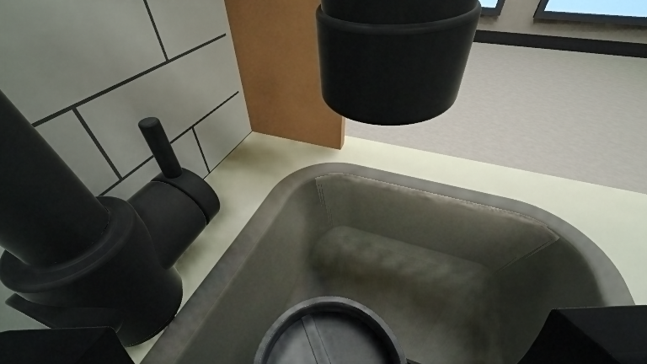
the tap lever lateral displacement relative to the gripper - 6.5 centimeters left.
the tap lever depth (from camera) - 11.6 centimeters.
in-hand camera vertical offset from the tool axis to the tap lever - 10.2 centimeters up.
